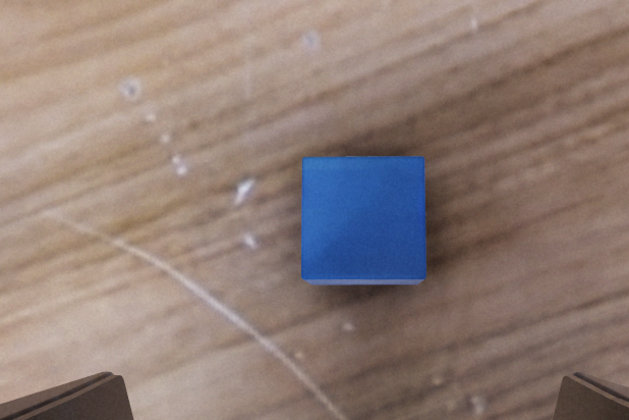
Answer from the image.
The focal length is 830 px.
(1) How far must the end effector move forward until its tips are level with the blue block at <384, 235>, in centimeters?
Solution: 5.7 centimeters ahead.
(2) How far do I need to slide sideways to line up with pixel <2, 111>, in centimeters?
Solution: Roughly 8.4 centimeters left for pixel <2, 111>.
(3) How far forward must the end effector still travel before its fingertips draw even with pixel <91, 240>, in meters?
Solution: Looks like 0.078 meters.
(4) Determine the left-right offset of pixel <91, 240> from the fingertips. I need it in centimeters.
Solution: Something like 6.1 centimeters left.
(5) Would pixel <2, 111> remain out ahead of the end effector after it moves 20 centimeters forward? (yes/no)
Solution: no
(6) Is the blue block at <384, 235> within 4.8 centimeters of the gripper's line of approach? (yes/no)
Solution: yes
